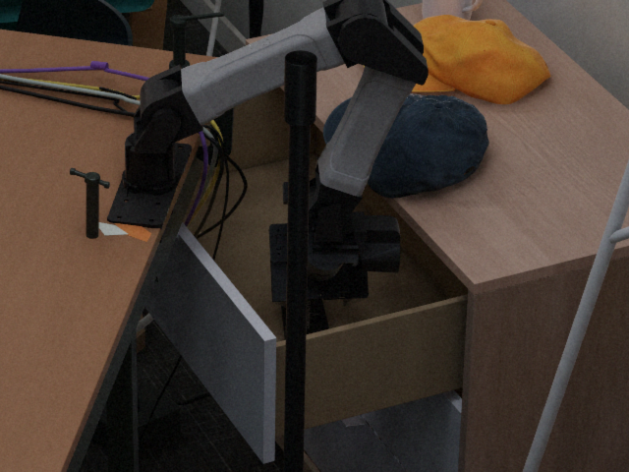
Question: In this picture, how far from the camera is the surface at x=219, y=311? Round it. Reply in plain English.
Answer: The camera sees the surface at x=219, y=311 at a depth of 3.7 metres.

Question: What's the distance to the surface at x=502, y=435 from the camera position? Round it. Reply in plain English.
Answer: The estimated depth of the surface at x=502, y=435 from the camera is 3.8 metres.

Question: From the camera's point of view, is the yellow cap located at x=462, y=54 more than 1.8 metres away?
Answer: Yes.

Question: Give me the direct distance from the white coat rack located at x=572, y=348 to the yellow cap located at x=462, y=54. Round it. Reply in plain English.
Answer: The white coat rack located at x=572, y=348 and the yellow cap located at x=462, y=54 sit about 0.6 metres from each other.

